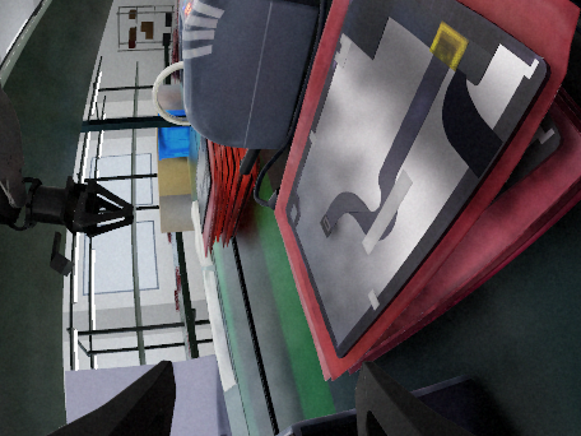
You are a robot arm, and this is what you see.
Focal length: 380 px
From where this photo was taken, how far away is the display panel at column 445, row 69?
15.0 cm
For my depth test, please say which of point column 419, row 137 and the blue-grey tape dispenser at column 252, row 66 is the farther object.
The blue-grey tape dispenser at column 252, row 66
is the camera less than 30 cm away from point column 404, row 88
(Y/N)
Y
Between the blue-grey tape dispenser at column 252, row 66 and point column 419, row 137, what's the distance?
26.7 cm
